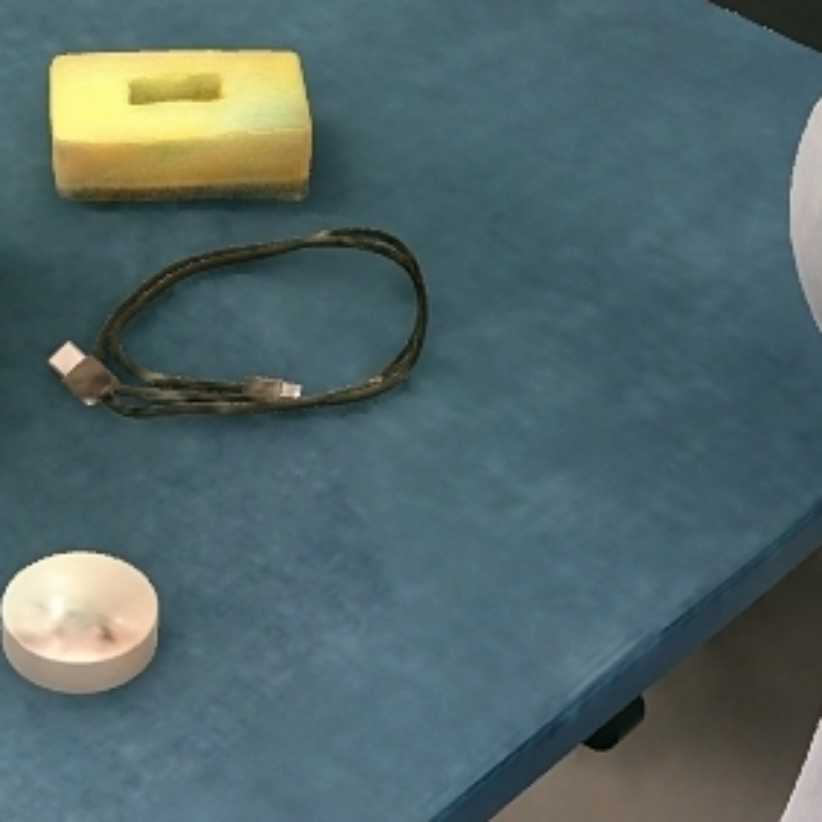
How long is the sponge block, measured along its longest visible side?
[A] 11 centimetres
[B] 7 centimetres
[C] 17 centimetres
[A]
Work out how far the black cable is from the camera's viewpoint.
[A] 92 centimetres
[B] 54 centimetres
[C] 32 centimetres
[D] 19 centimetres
[A]
